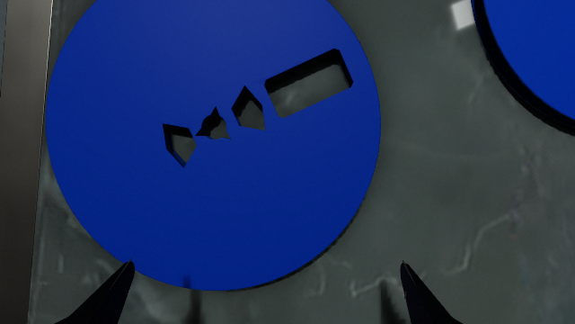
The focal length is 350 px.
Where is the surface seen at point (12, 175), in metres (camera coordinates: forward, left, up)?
(0.198, 0.156, -0.007)

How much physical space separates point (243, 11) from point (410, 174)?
5.02 inches

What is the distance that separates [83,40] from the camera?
0.18m

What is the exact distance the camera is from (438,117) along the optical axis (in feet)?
0.65

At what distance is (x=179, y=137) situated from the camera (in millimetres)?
198

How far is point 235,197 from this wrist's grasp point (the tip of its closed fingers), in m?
0.05

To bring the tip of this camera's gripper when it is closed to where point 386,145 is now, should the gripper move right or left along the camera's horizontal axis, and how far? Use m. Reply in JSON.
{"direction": "right", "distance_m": 0.065}

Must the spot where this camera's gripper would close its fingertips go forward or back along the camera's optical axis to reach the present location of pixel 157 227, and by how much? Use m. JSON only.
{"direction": "forward", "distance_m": 0.041}

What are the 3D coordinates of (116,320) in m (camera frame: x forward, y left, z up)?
(0.123, 0.060, -0.055)

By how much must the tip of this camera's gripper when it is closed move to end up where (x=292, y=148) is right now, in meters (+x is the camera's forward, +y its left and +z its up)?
(0.040, -0.011, 0.041)

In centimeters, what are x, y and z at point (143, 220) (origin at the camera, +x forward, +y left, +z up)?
(18.9, 7.8, -3.1)

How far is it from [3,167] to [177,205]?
0.10 metres

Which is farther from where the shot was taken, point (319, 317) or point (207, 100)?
point (319, 317)

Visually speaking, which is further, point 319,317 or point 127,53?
point 319,317

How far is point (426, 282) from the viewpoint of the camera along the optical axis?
0.672 ft

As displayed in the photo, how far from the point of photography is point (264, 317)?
0.20 metres

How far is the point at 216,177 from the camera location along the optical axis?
0.19m

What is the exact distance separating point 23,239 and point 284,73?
0.18 meters

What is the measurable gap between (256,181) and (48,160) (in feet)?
0.39

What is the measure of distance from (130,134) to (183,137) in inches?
1.08

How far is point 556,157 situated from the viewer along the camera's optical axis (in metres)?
0.20

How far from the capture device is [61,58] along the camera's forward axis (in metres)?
0.18

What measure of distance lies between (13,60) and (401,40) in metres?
0.22

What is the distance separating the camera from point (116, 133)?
186 mm
